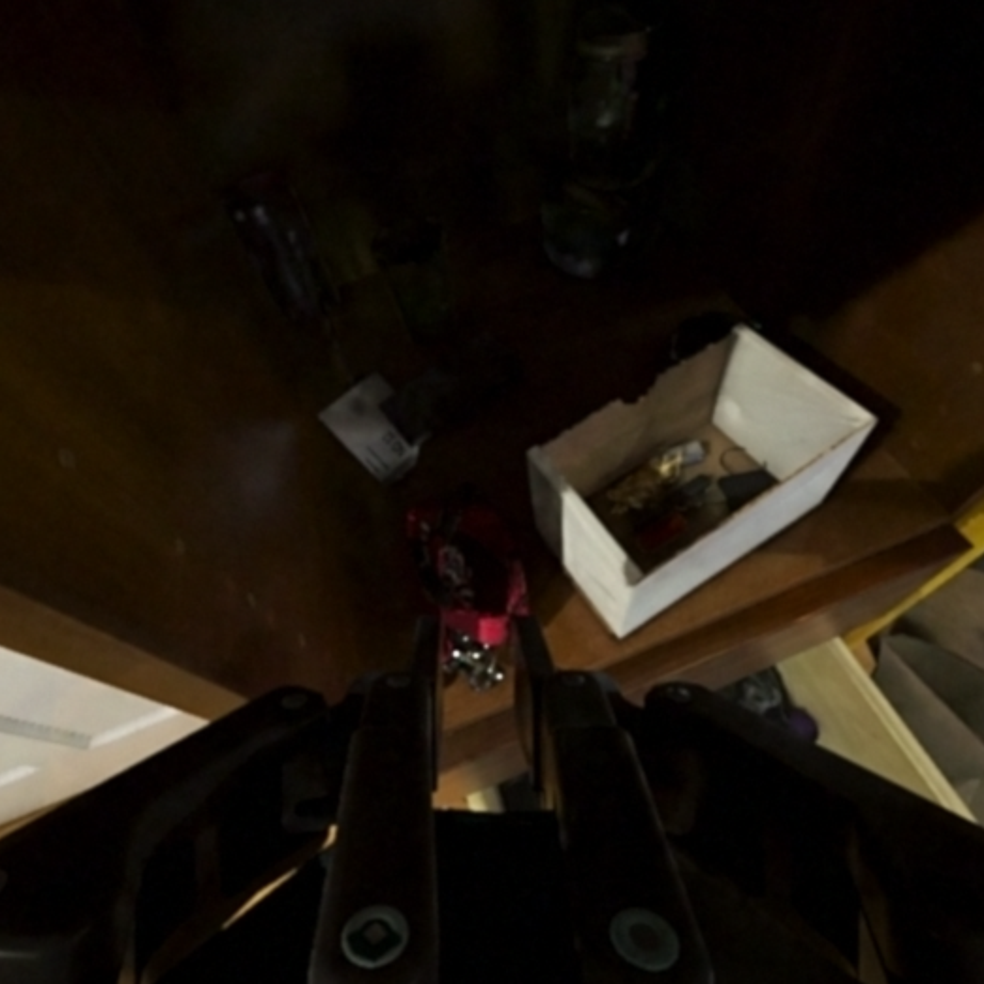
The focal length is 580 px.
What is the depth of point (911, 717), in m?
1.02
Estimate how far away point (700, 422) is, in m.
0.37
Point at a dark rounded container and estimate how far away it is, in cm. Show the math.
Location: (584, 213)
Edge pixels: (542, 212), (660, 227)
Span in pixels = sqrt((660 - 542)^2 + (227 - 212)^2) = 119 px
Actual span: about 9.4 cm
Depth = focal length * actual span / span in pixels = 580 * 9.4 / 119 = 45.8 cm
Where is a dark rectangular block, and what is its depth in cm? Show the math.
Location: (478, 362)
Edge pixels: (393, 427), (506, 347)
Span in pixels = sqrt((506 - 393)^2 + (427 - 347)^2) = 138 px
Actual span: about 10.7 cm
Depth = focal length * actual span / span in pixels = 580 * 10.7 / 138 = 45.0 cm
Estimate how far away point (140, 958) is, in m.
0.08
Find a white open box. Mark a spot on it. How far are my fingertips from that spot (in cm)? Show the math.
Where the fingertips would meet: at (479, 658), depth: about 15.6 cm
White open box: at (618, 437), depth: about 32.9 cm
Forward = object depth - fingertip depth = 32.9 - 15.6 = 17.3 cm
Right of the fingertips: about 8.4 cm
Down from the fingertips: about -5.1 cm
Distance = sqrt(forward^2 + right^2 + down^2) = sqrt(17.3^2 + 8.4^2 + (-5.1)^2) = 19.9 cm
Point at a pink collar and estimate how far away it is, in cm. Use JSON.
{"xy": [429, 522], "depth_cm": 35.0}
